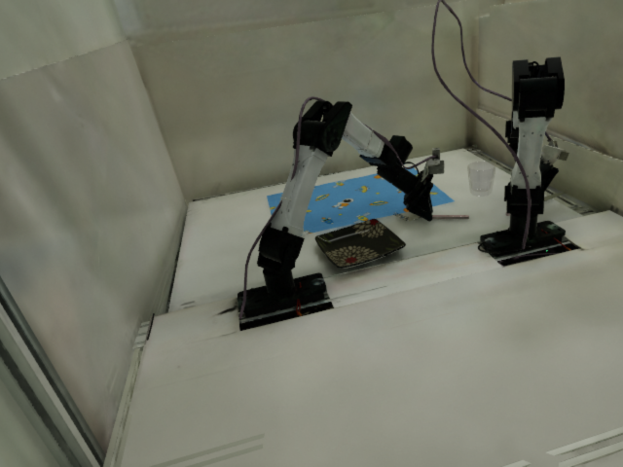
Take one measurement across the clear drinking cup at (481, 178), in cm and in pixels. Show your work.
Physical span: about 11.6 cm
Opposite edges: (481, 161), (481, 196)
Apparent span = 196 - 161 = 35 px
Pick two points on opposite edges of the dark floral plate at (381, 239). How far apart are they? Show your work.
Physical span: about 20.0 cm
Opposite edges: (324, 254), (394, 233)
Apparent span = sqrt((394 - 324)^2 + (254 - 233)^2) = 73 px
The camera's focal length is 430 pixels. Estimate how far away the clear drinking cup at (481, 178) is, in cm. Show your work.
Depth = focal length * physical span / apparent span = 430 * 11.6 / 35 = 142.5 cm
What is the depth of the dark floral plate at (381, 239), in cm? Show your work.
Depth = focal length * physical span / apparent span = 430 * 20.0 / 73 = 117.8 cm
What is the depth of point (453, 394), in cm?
70.7
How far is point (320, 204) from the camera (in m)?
1.44
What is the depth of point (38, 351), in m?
0.57
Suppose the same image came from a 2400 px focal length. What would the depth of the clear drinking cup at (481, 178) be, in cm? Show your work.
Depth = focal length * physical span / apparent span = 2400 * 11.6 / 35 = 795.4 cm
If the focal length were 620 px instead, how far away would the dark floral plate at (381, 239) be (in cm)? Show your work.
Depth = focal length * physical span / apparent span = 620 * 20.0 / 73 = 169.9 cm
